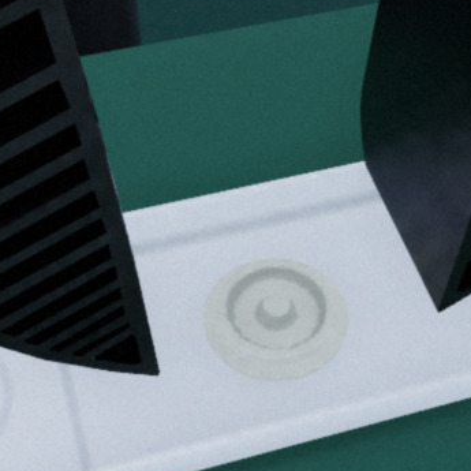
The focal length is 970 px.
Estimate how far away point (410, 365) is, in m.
0.121
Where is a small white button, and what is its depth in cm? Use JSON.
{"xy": [291, 320], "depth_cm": 12.2}
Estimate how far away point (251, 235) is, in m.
0.132
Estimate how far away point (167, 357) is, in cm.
12.0
